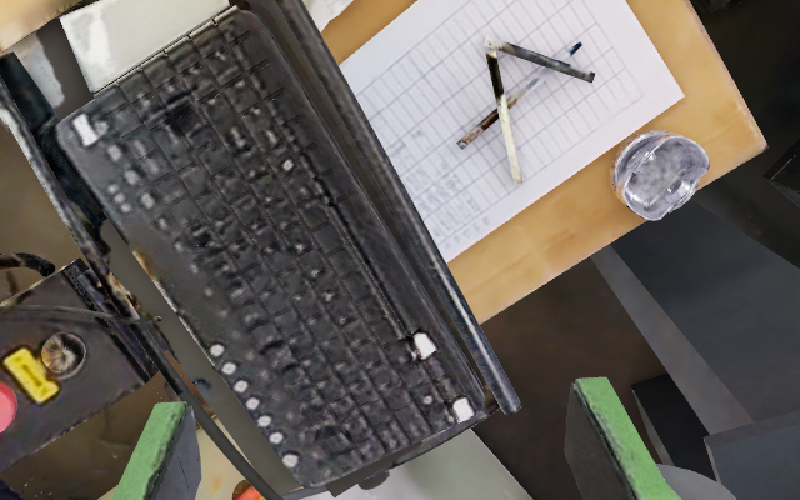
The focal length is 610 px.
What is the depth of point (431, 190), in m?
0.594
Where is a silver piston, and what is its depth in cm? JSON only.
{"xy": [640, 161], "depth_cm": 54.6}
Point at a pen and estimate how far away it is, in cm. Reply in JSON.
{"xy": [548, 61], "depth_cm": 53.3}
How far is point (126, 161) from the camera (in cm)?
39.9
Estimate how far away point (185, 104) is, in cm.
38.4
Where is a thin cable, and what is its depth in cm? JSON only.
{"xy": [108, 316], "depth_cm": 43.4}
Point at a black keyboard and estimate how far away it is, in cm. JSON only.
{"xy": [183, 136], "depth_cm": 39.3}
